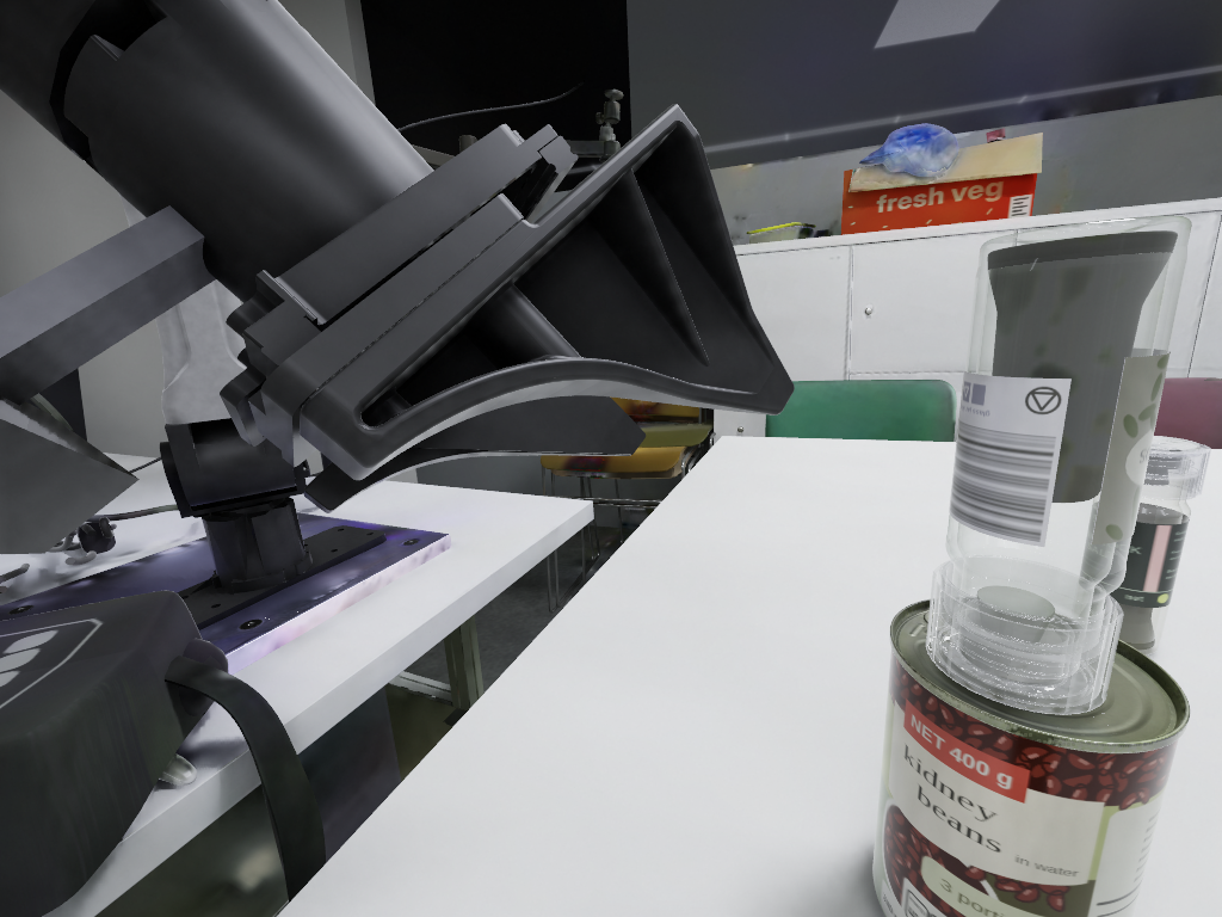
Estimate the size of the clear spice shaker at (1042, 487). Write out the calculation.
True span ≈ 13.1 cm
Opposite edges: (1005, 704), (1089, 222)
Span in pixels = √((1089 - 1005)² + (704 - 222)²) = 489 px
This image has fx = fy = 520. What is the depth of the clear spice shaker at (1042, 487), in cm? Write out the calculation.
Distance from the camera = focal length · true span / span in pixels = 520 · 13.1 / 489 = 13.9 cm
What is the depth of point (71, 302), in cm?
9.7
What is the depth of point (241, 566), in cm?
40.0
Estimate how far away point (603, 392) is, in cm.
11.4
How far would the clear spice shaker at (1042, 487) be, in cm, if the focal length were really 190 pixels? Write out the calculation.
Distance from the camera = focal length · true span / span in pixels = 190 · 13.1 / 489 = 5.1 cm
